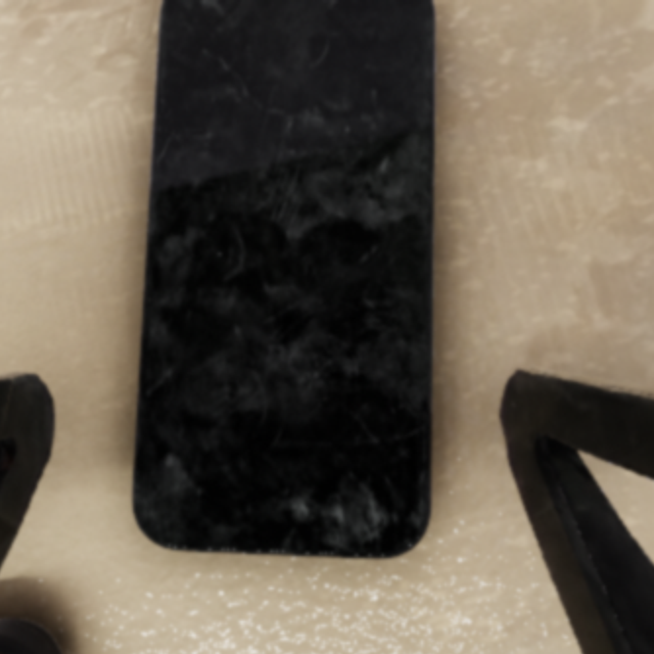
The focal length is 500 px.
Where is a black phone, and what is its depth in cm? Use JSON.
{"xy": [318, 108], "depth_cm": 12.6}
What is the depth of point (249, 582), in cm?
12.5
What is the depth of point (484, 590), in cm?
12.5
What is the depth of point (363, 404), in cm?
12.0
